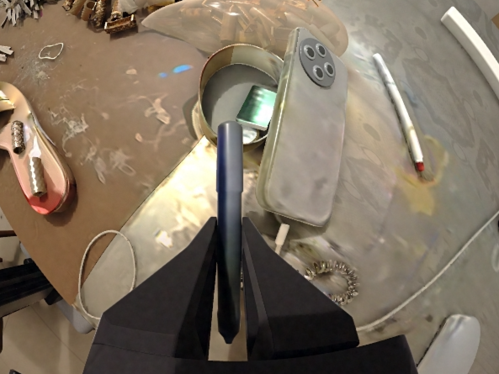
The real-world width of the blue pen is close to 1.1 cm.
The z-distance from the camera to the power strip at pixel (453, 28) is 20.9 cm.
The camera's distance to the phone at pixel (296, 187) comes out to 15.8 cm.
The blue pen sits 10.5 cm from the camera.
The beige sandal appears at a camera distance of 18.6 cm.
